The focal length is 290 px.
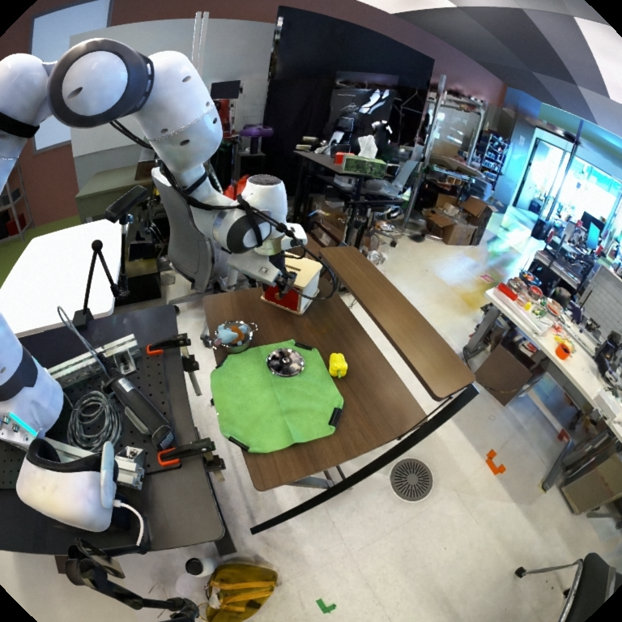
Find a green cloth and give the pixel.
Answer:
(301, 416)

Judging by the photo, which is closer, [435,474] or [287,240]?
[287,240]

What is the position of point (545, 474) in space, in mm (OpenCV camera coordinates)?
(1442, 1003, 1126)

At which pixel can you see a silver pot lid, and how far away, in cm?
(275, 359), 72.7 cm

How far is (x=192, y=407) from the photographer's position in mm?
1293

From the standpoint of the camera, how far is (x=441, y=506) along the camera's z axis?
103.7 cm

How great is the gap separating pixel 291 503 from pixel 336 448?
2.303 feet

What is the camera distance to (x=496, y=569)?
0.74 meters

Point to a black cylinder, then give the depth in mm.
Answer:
[123, 389], 451 mm

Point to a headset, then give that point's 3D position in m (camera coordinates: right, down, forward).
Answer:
(87, 499), at (-0.283, 0.239, 0.226)

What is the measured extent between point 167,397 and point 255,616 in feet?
3.24

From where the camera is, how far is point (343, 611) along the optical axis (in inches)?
26.13

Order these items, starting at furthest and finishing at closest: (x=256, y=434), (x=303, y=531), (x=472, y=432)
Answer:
(x=472, y=432)
(x=303, y=531)
(x=256, y=434)

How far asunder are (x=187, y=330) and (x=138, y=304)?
1.594 feet

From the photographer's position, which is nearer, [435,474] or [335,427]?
[335,427]

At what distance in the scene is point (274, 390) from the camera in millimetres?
661

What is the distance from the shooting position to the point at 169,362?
59.0 centimetres

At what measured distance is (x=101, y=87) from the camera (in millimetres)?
154

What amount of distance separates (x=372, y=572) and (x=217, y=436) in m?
0.93

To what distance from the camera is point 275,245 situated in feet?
2.06

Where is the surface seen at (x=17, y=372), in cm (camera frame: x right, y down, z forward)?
(-47.9, 10.1, 28.0)
